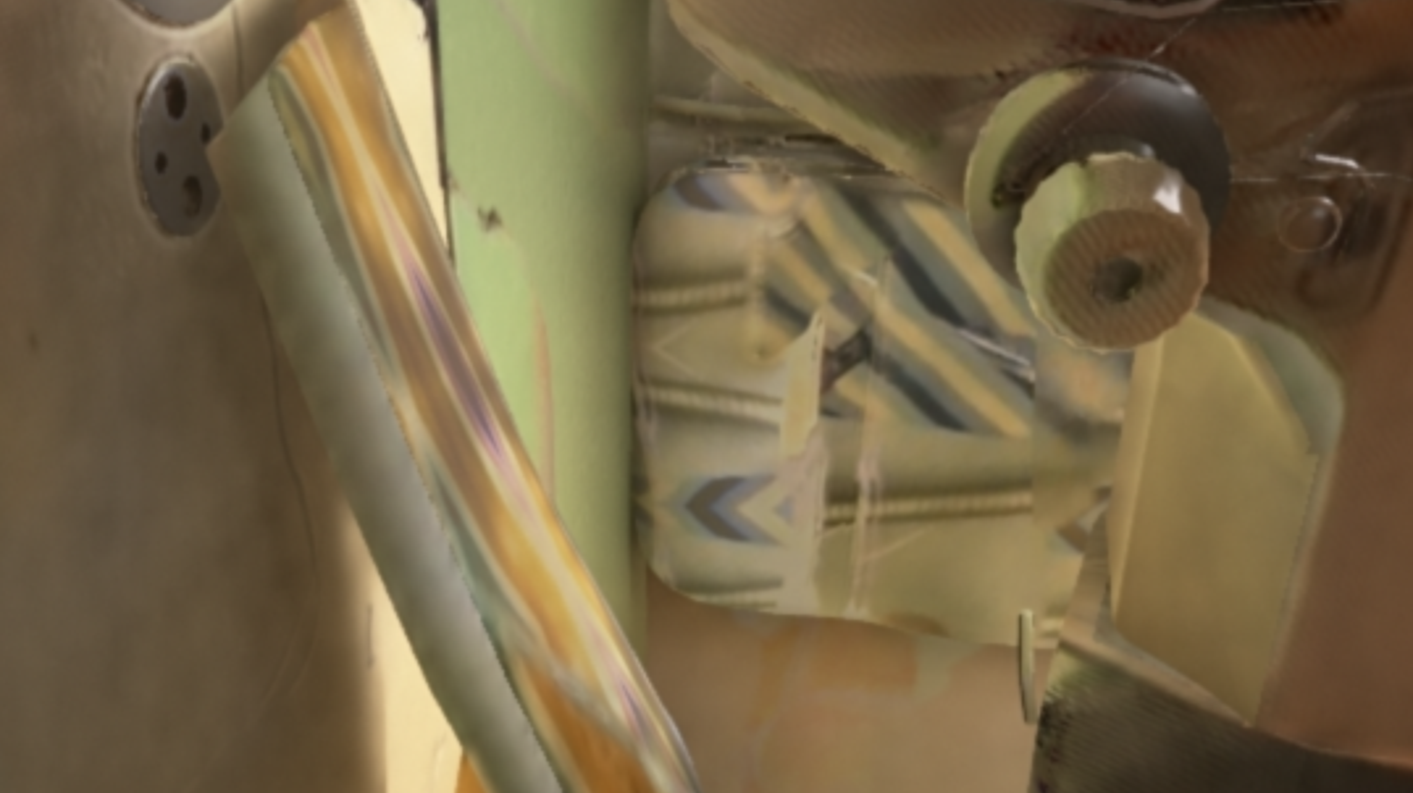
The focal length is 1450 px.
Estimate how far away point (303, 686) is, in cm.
26.6
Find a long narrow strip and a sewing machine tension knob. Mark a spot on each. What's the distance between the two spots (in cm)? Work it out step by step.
Long narrow strip: pixel (369, 350), depth ≈ 15.2 cm
Sewing machine tension knob: pixel (1109, 221), depth ≈ 13.4 cm
Difference across the image ≈ 7.3 cm
Depth difference = 15.2 − 13.4 = 1.8 cm
Total distance = √(difference across the image² + depth difference²) = √(7.3² + 1.8²) = 7.5 cm
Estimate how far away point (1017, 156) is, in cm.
15.3
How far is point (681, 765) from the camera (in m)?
0.211
